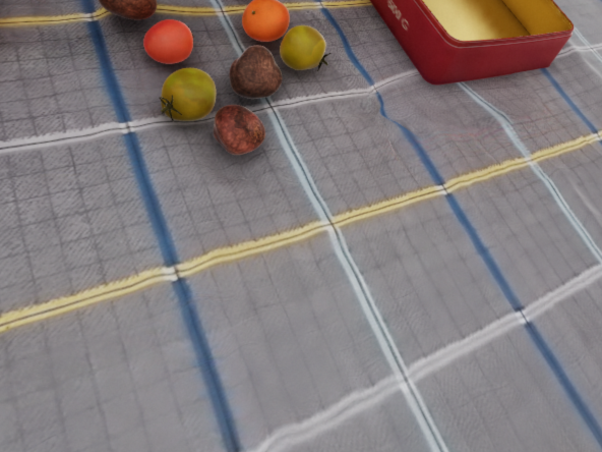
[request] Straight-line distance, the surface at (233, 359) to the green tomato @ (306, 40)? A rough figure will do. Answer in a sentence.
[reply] Taking depth into account, the surface at (233, 359) and the green tomato @ (306, 40) are 24 cm apart.
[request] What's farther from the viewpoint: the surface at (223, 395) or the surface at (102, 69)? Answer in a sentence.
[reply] Of the surface at (223, 395) and the surface at (102, 69), the one with the larger depth is the surface at (102, 69).
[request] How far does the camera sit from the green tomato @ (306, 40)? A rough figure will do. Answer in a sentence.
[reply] The green tomato @ (306, 40) lies at roughly 44 cm from the camera.
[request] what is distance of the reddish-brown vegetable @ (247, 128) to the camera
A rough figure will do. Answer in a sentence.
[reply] From where the picture was taken, the reddish-brown vegetable @ (247, 128) is about 38 cm away.
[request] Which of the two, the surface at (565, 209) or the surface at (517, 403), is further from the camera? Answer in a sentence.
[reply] In this photo, of the surface at (565, 209) and the surface at (517, 403), the more distant one is the surface at (565, 209).
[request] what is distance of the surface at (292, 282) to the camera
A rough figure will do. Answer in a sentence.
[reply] In this image, the depth of the surface at (292, 282) is roughly 37 cm.
